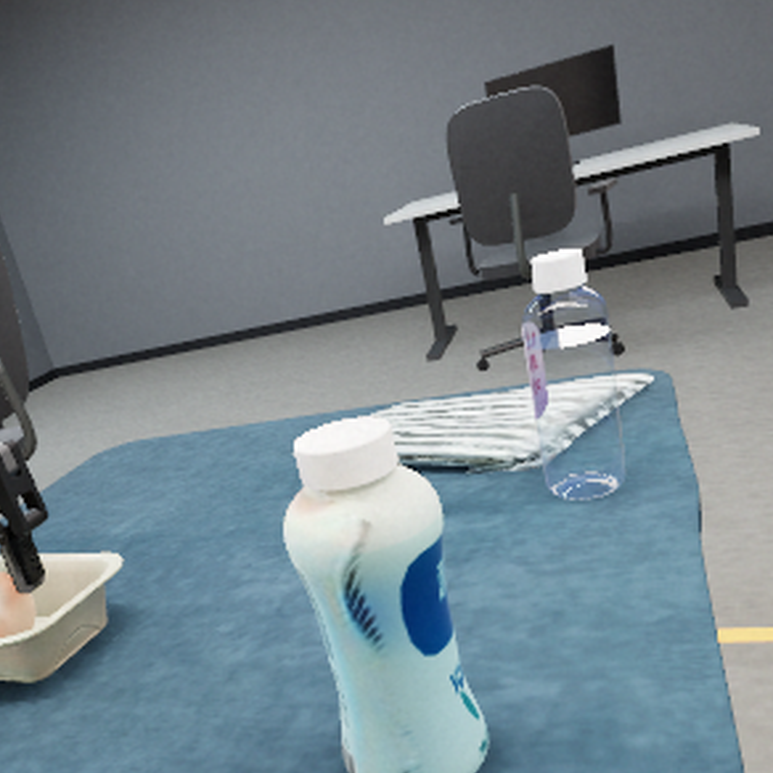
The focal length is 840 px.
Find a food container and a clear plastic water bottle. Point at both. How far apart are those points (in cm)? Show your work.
Food container: pixel (72, 578), depth ≈ 64.1 cm
Clear plastic water bottle: pixel (551, 334), depth ≈ 57.7 cm
Offset in the image plane ≈ 38.4 cm
Depth offset = 64.1 - 57.7 = 6.4 cm
Total distance = √(offset in the image plane² + depth offset²) = √(38.4² + 6.4²) = 38.9 cm
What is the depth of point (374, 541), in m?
0.33
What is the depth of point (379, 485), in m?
0.34
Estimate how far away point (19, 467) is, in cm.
54.5
